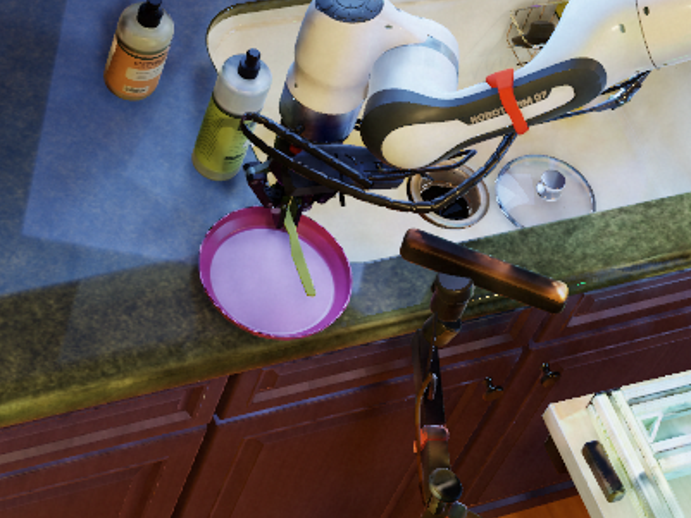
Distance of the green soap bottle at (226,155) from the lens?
About 2.55 m

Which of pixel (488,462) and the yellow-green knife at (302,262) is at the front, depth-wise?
The yellow-green knife at (302,262)

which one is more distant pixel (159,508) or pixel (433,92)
Pixel (159,508)

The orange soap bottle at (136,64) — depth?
About 2.56 m

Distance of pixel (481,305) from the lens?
About 2.60 m

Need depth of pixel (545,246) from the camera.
About 2.67 m

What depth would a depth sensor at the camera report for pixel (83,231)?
About 2.50 m

